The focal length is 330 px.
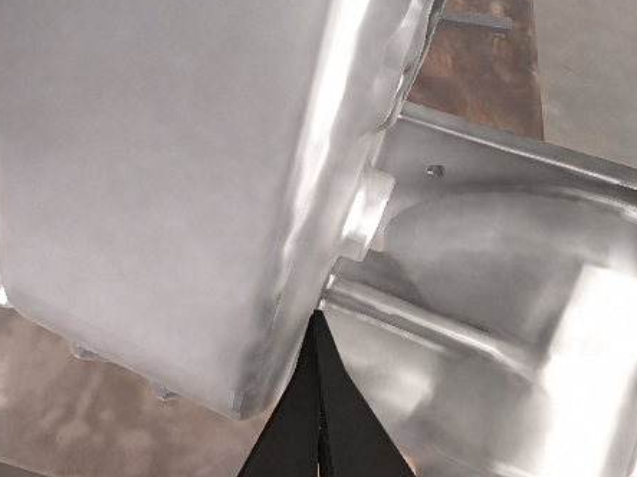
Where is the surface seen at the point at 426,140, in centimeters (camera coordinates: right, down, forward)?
(4.9, -4.4, 14.9)

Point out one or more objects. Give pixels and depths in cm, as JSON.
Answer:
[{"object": "flat grey metal bar", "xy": [482, 23], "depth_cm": 44.6}]

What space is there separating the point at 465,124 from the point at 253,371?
13.2cm

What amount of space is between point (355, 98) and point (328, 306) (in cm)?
11.7

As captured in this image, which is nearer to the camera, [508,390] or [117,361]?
[117,361]

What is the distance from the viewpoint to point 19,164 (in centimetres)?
5.9

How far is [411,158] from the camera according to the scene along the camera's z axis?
0.534ft

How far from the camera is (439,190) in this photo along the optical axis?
0.569ft

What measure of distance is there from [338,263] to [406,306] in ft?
0.130

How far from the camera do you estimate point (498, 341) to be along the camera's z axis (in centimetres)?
13.3

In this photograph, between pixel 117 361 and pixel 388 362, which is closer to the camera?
pixel 117 361

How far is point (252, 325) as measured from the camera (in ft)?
0.198

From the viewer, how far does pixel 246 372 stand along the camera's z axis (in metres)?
0.067

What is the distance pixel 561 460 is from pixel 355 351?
83 mm

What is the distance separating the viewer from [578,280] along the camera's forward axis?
0.421 ft

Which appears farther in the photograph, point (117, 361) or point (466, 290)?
point (466, 290)

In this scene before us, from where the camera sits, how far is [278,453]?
0.070m

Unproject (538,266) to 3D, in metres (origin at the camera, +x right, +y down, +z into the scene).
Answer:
(0.088, 0.011, 0.133)
